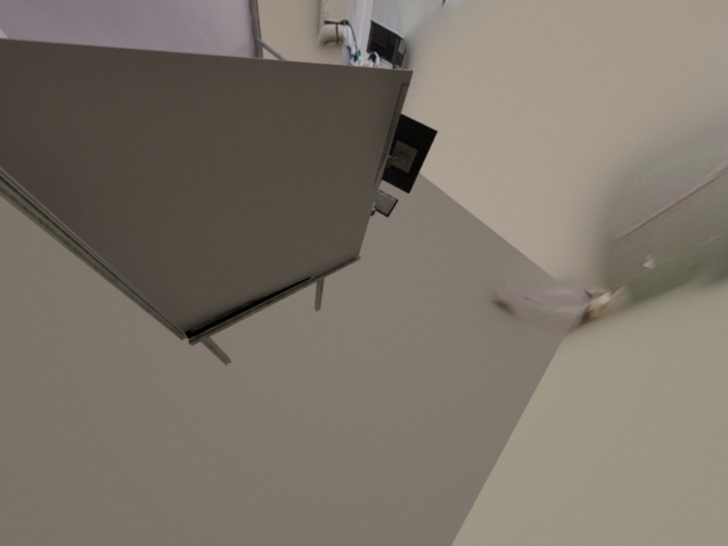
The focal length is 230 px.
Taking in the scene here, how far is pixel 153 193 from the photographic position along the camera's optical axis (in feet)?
1.985

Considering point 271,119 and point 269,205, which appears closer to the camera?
point 271,119

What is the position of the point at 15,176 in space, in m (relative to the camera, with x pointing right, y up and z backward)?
(-0.687, 0.190, -0.447)

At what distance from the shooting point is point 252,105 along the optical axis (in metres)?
0.592

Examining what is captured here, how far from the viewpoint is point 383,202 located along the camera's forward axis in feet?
4.475

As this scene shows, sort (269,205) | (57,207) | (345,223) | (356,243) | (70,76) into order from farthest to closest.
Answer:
1. (356,243)
2. (345,223)
3. (269,205)
4. (57,207)
5. (70,76)

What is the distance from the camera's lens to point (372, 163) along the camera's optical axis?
1.007 metres

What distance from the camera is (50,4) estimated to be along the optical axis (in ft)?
2.984

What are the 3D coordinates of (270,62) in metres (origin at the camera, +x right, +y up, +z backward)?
(-0.227, 0.512, -0.550)

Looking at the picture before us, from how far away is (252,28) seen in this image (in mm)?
1339

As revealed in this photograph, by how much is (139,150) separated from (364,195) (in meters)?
0.813

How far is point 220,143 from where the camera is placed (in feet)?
2.008

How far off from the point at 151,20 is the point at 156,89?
1.189 meters

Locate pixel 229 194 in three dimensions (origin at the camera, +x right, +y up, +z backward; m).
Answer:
(-0.431, 0.253, -0.730)

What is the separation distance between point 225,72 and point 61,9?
3.905 ft

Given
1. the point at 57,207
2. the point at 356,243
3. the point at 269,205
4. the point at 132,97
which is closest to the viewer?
the point at 132,97

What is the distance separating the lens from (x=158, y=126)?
0.516 metres

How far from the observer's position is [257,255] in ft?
3.292

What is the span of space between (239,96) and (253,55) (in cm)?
132.5

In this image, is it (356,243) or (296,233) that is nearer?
(296,233)

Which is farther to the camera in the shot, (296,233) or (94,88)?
(296,233)

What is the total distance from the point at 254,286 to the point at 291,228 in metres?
0.383

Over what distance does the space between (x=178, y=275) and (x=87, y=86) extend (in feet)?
1.874
